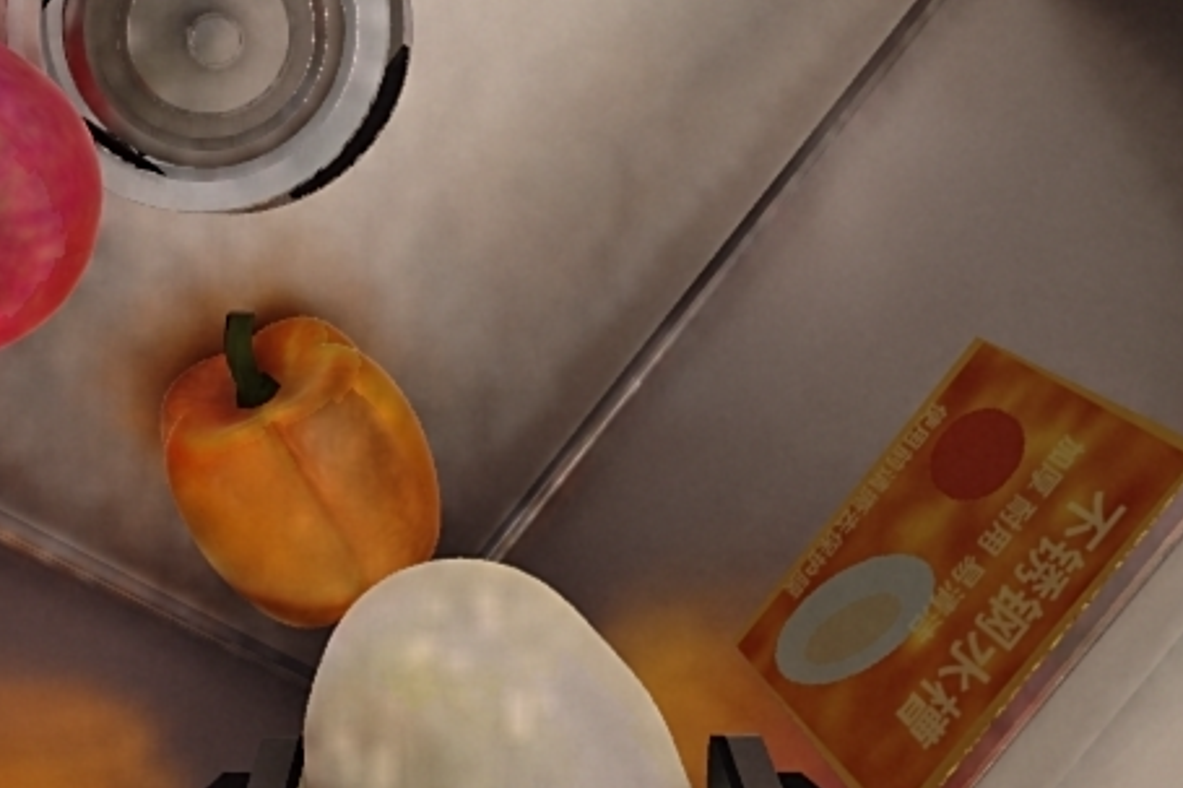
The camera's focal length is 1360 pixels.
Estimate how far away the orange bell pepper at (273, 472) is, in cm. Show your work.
True size ≈ 7.2 cm
Edge pixels: (189, 530), (400, 388)
Size in the image = √((400 - 189)² + (530 - 388)²) = 254 px
Depth = focal length · true size / size in the image = 1360 · 7.2 / 254 = 38.6 cm
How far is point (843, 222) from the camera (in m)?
0.448
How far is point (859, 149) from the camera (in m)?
0.462
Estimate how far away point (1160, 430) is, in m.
0.323
